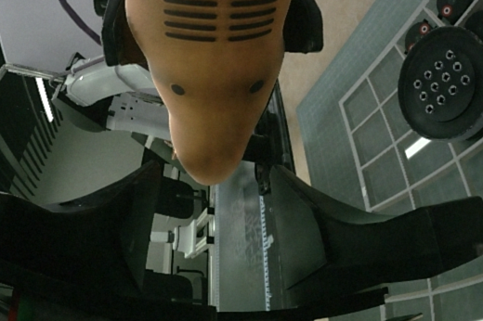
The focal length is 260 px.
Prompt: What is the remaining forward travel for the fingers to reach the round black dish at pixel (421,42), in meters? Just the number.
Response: 0.12

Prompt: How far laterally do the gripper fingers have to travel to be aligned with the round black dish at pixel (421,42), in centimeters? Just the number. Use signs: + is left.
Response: -20

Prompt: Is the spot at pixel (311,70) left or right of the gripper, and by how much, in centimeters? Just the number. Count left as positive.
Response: -17

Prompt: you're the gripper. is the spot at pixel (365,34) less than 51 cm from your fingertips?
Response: Yes.

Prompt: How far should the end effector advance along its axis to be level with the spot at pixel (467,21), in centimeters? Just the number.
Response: 10

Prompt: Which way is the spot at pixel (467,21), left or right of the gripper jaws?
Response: right

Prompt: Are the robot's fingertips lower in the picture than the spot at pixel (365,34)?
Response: Yes.

